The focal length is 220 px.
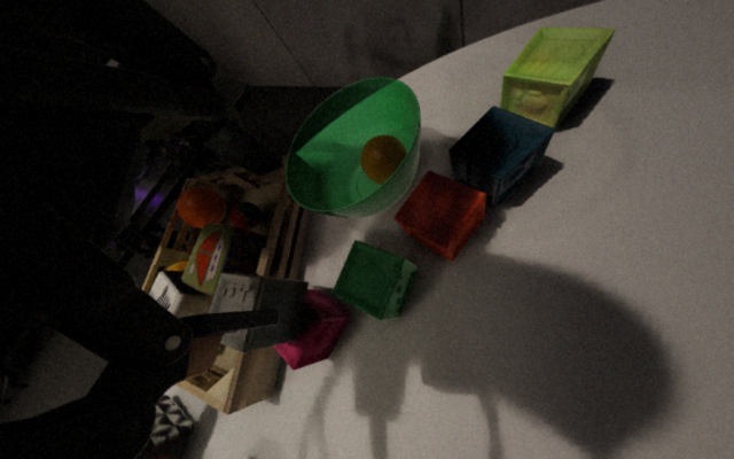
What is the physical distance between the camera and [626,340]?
0.488 ft

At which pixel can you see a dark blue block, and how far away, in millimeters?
(500, 149), 175 millimeters

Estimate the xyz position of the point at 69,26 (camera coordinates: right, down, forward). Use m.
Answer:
(-0.105, -0.071, 0.076)

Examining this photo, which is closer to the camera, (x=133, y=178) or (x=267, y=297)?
(x=133, y=178)

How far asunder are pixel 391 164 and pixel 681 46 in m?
0.267

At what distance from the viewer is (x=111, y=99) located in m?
0.064

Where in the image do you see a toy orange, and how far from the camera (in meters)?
(204, 209), 0.362 meters

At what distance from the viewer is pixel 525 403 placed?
0.160 meters

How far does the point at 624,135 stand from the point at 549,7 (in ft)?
3.035

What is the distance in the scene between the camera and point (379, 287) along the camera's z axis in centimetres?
18.5

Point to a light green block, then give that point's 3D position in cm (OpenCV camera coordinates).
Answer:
[570, 51], at (16.7, -14.6, 17.7)

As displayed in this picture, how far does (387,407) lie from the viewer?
19.8 centimetres

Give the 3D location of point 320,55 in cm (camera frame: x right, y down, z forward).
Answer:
(-30.7, -114.8, 142.6)

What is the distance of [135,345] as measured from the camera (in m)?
0.059

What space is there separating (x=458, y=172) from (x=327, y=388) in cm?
26.3

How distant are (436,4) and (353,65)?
0.638 metres

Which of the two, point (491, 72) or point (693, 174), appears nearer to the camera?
point (693, 174)

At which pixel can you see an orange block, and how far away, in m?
(453,215), 0.177 m

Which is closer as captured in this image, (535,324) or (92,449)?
(92,449)

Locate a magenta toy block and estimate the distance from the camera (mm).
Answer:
(315, 313), 199 mm

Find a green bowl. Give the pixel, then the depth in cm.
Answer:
[315, 184], 26.9 cm

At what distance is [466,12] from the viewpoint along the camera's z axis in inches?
32.88

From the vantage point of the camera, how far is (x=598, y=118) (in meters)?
0.198
